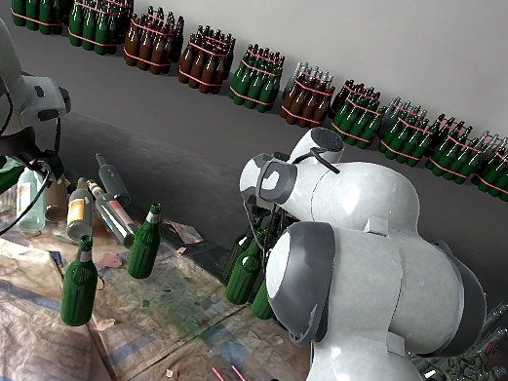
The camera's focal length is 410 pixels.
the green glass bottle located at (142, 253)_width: 0.2 ft
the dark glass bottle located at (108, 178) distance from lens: 4.6 ft
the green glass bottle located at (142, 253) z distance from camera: 3.7 ft
